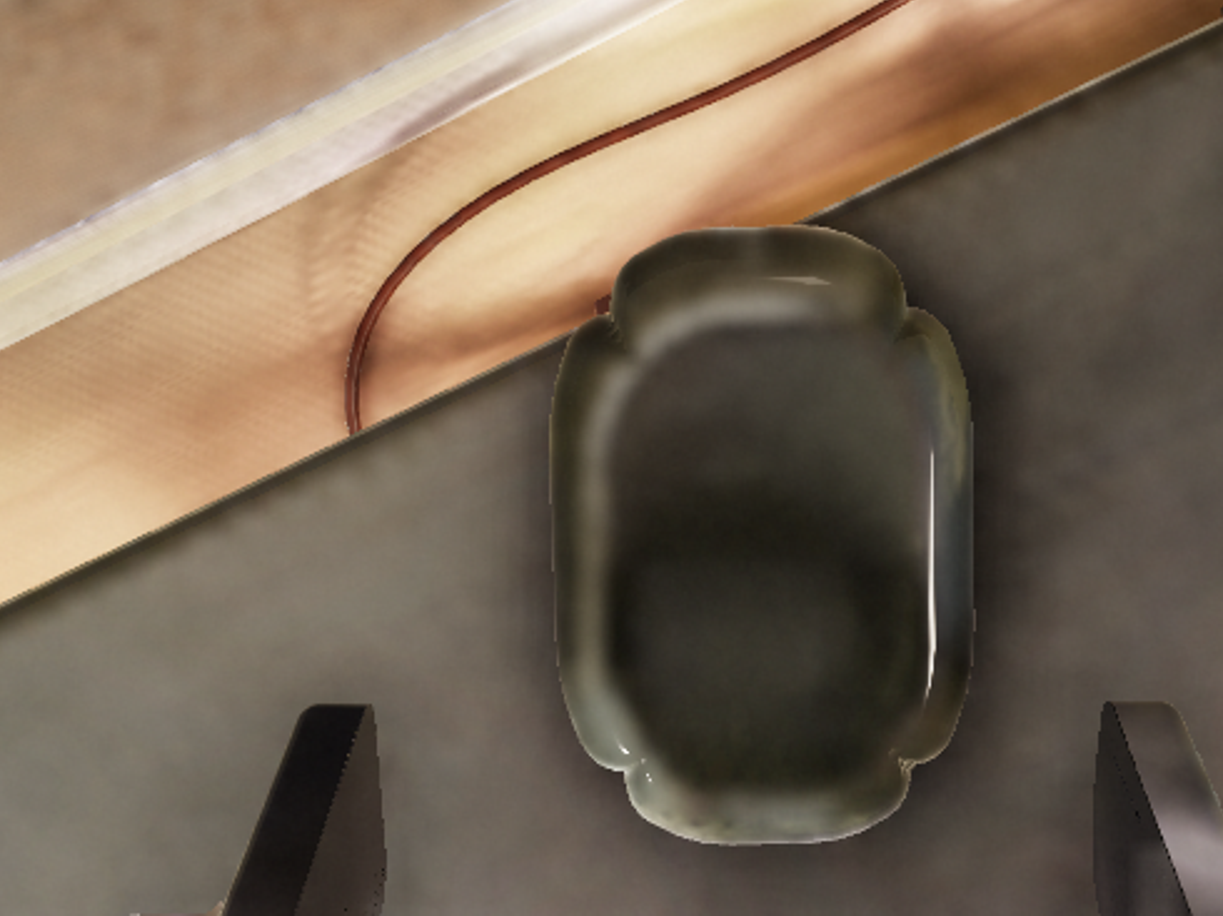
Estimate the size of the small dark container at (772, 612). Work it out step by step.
Real size ~ 6.7 cm
Opposite edges: (758, 227), (766, 843)
Size in pixels = sqrt((766 - 758)**2 + (843 - 227)**2) = 616 px
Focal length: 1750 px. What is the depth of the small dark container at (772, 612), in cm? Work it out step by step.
Distance = focal length * real size / size in pixels = 1750 * 6.7 / 616 = 19.0 cm
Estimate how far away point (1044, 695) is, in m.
0.208
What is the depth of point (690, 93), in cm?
85.2
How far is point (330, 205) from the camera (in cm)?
85.8
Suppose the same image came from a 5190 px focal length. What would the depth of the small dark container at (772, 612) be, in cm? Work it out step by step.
Distance = focal length * real size / size in pixels = 5190 * 6.7 / 616 = 56.4 cm
